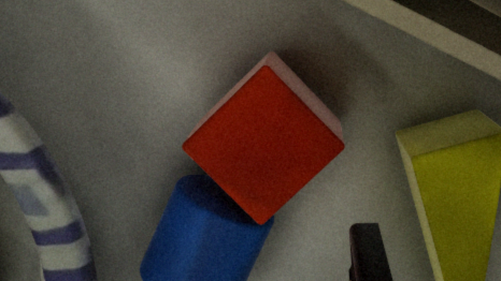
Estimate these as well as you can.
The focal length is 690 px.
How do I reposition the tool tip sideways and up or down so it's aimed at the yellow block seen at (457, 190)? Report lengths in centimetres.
0.2 right; 1.2 up

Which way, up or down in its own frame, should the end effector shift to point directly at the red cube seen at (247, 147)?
up

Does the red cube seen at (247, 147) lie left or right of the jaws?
left

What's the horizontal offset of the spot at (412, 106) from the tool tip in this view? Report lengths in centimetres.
0.6 left

